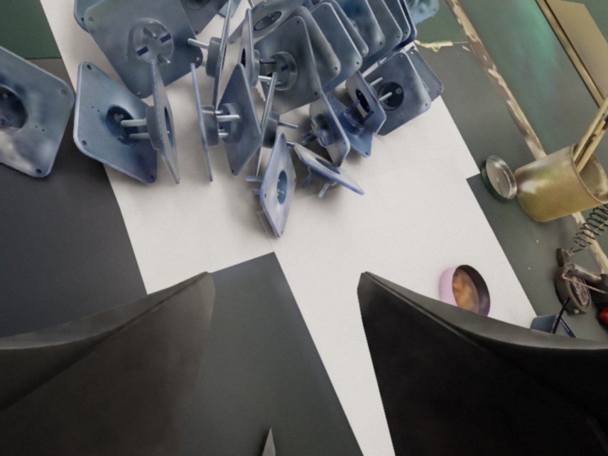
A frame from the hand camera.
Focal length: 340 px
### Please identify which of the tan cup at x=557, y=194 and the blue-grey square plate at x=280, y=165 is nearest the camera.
the blue-grey square plate

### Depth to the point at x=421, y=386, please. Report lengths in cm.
about 7.5 cm

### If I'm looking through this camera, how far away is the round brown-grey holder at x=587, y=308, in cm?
about 48.8 cm

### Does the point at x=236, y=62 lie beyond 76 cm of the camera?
no

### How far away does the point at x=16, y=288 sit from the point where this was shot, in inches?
about 7.4 in

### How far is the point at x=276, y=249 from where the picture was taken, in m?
about 0.283 m

